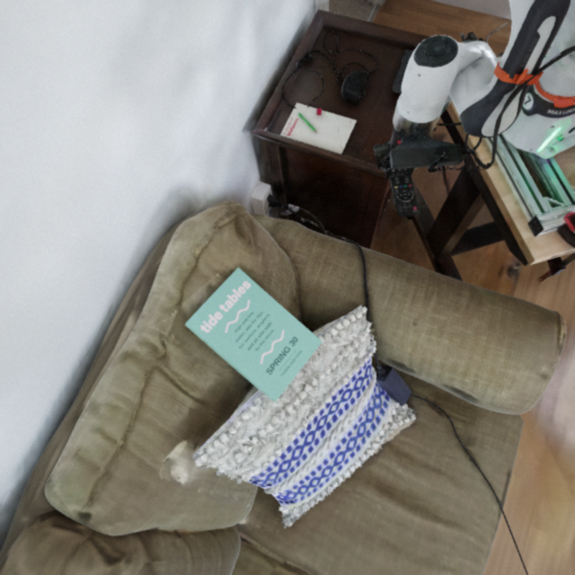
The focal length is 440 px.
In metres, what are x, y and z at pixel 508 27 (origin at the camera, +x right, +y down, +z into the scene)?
(1.103, -1.300, 2.187)

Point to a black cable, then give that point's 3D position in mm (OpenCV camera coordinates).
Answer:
(306, 57), at (59, -702, 1332)

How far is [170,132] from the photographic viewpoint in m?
0.94

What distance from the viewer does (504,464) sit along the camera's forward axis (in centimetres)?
109.6

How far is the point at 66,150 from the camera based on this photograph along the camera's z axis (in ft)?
2.26

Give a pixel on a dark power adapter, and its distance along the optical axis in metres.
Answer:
(393, 387), 1.106 metres

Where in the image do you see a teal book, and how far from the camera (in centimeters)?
[218, 321], 87.6 centimeters

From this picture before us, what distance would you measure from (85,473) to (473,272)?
1539mm

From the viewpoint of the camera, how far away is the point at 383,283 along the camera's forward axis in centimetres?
103.2

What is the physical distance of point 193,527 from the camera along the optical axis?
92.1 centimetres

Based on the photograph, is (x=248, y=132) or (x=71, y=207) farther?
(x=248, y=132)

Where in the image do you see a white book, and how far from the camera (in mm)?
(329, 129), 1250 mm

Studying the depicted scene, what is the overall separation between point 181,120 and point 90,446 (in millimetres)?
695

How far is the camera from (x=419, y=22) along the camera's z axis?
2240 millimetres

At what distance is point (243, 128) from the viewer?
1269mm

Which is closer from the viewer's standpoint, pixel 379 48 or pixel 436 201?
pixel 379 48

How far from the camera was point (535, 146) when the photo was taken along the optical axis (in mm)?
1042

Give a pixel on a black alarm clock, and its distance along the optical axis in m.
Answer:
(353, 87), 1.253 m

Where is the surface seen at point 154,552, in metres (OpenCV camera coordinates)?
(-0.259, 0.517, 0.855)

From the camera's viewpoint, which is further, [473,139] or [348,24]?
[348,24]

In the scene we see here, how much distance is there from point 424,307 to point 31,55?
0.86 m

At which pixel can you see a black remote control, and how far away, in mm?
[397, 179], 1041 mm

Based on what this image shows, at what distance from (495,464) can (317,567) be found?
20.14 inches
